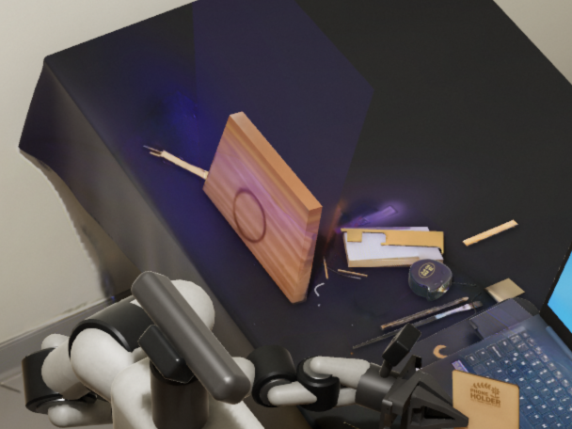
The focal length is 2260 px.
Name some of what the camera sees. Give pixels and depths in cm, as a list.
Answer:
- wooden board (250, 206): 327.4 cm
- large tan wooden panel (489, 398): 282.1 cm
- white-topped block (356, 254): 330.2 cm

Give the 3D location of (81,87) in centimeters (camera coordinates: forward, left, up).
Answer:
(355.4, 32.1, 19.8)

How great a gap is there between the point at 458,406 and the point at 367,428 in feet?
0.929

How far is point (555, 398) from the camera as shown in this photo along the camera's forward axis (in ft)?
10.196

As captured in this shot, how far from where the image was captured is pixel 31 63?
3.640 meters

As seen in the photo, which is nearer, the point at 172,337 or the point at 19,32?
the point at 172,337

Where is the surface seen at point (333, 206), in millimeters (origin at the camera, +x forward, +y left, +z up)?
(3390, -71, 12)

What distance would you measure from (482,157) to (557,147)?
120 mm

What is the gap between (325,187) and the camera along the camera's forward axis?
3416 mm

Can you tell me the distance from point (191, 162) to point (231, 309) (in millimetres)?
299

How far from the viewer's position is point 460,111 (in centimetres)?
353.0

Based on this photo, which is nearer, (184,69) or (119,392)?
(119,392)

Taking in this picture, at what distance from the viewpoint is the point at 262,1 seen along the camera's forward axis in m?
3.695

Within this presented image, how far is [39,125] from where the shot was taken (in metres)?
3.678

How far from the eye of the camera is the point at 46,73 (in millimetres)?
3608

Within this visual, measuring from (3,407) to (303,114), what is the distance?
938mm

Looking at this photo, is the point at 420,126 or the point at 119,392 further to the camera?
the point at 420,126

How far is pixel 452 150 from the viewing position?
3472 millimetres
